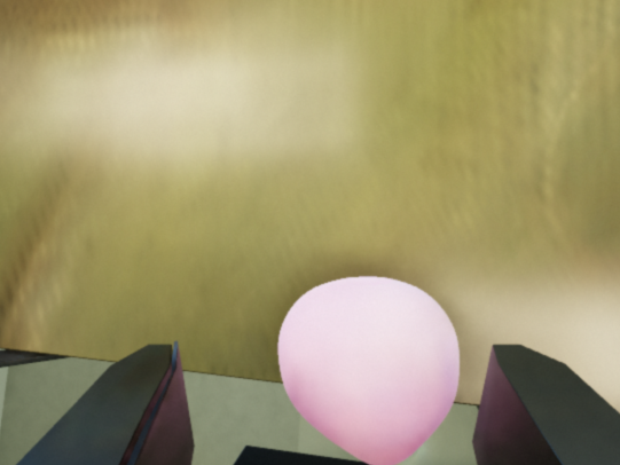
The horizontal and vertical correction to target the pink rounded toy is 1.2 cm right and 0.6 cm up.
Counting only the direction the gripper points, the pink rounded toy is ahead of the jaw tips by 0.8 cm.
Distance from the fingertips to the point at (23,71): 15.4 cm.
